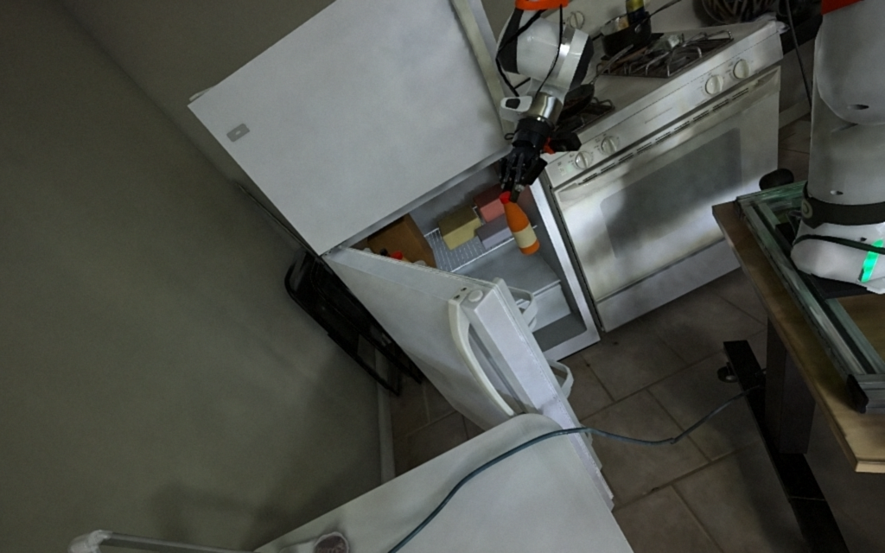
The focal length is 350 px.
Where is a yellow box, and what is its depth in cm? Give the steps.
Position in the image: (468, 220)
Edges: (441, 237), (477, 216)
Span in the image = sqrt((477 - 441)**2 + (237 - 216)**2) = 42 px
Real span ~ 17.8 cm
Depth = focal length * real span / span in the image = 350 * 17.8 / 42 = 148.3 cm
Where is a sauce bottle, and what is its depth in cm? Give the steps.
Position in the image: (523, 241)
Edges: (503, 192), (533, 253)
Span in the image = sqrt((533 - 503)**2 + (253 - 192)**2) = 68 px
Real span ~ 16.9 cm
Depth = focal length * real span / span in the image = 350 * 16.9 / 68 = 87.0 cm
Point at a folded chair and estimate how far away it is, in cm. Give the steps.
Position in the image: (345, 331)
Edges: (291, 261), (385, 388)
Span in the image = sqrt((385 - 291)**2 + (388 - 261)**2) = 158 px
Real span ~ 83.4 cm
Depth = focal length * real span / span in the image = 350 * 83.4 / 158 = 184.7 cm
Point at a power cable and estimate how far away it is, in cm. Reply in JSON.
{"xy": [573, 430], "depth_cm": 63.7}
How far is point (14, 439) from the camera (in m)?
0.59
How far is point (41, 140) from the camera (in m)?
0.93
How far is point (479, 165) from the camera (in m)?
1.08
